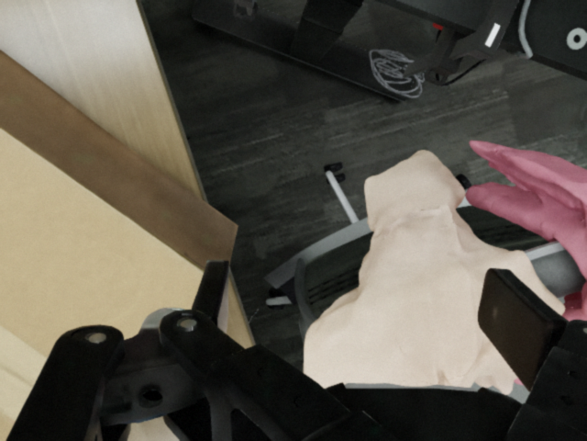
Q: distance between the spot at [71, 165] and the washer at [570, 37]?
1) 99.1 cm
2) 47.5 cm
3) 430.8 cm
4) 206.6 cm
2
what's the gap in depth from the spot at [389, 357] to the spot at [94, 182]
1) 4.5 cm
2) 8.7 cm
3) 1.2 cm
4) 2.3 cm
2
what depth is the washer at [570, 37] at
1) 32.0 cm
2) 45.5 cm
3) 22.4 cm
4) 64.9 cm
2
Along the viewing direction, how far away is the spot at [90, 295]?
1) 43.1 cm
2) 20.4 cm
1
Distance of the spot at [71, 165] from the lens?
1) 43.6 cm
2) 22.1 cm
1
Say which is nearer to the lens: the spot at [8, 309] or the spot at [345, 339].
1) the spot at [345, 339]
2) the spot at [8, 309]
1
